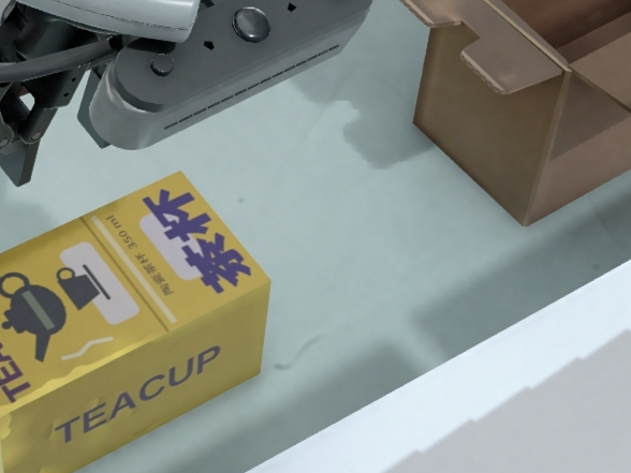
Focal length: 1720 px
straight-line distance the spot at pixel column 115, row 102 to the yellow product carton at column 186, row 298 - 28.1 cm
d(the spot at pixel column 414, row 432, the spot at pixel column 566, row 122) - 55.0 cm
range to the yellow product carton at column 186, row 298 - 88.2 cm
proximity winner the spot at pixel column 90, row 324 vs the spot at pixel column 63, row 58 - the spot at pixel column 63, row 58
